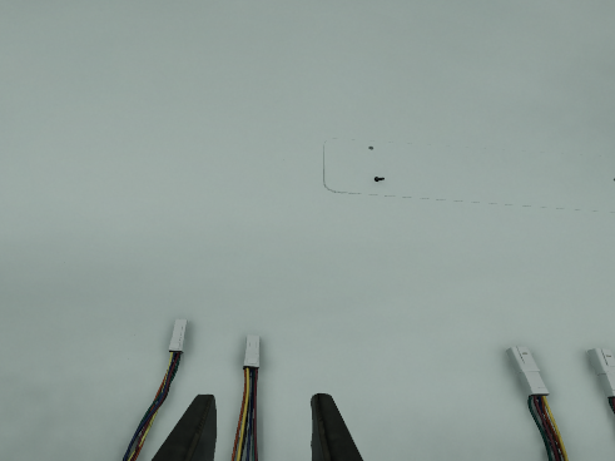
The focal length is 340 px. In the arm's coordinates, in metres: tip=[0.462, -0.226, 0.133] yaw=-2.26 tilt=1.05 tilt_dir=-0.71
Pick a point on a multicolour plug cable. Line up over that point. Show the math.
Multicolour plug cable: at (251, 366)
Where the gripper would land: (264, 434)
Offset right in the image: about -0.008 m
Offset up in the image: about 0.033 m
Image right, in the arm's axes = (cos(yaw), sin(yaw)) = (cos(-2.26), sin(-2.26)) = (-0.636, -0.772)
Image up, in the arm's axes = (-sin(yaw), cos(yaw)) = (0.772, -0.636)
Move = offset right * image right + offset up * image up = -0.008 * (-0.636, -0.772) + 0.033 * (0.772, -0.636) = (0.031, -0.015) m
Target = tip + move = (0.462, -0.226) + (0.031, -0.015) = (0.493, -0.241) m
Distance to move = sqrt(0.031^2 + (-0.015)^2) = 0.034 m
Lined up already (within 0.02 m)? 0.034 >= 0.02, so no
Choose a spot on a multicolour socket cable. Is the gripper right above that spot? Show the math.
Multicolour socket cable: at (531, 388)
Where the gripper would land: (264, 434)
Offset right in the image: about 0.152 m
Offset up in the image: about 0.025 m
Image right, in the arm's axes = (cos(yaw), sin(yaw)) = (cos(-2.26), sin(-2.26)) = (-0.636, -0.772)
Image up, in the arm's axes = (-sin(yaw), cos(yaw)) = (0.772, -0.636)
Move = offset right * image right + offset up * image up = 0.152 * (-0.636, -0.772) + 0.025 * (0.772, -0.636) = (-0.077, -0.133) m
Target = tip + move = (0.462, -0.226) + (-0.077, -0.133) = (0.385, -0.359) m
Distance to move = sqrt((-0.077)^2 + (-0.133)^2) = 0.154 m
Lined up (within 0.02 m)? 0.154 >= 0.02, so no
